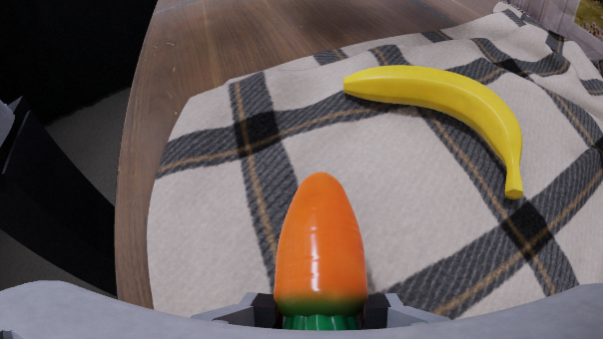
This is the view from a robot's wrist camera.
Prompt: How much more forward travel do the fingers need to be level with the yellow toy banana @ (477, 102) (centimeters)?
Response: 8.3 cm.

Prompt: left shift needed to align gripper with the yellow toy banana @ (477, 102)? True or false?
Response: False.

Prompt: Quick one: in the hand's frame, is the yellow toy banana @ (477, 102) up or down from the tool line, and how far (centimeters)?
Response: Up 11.8 cm.

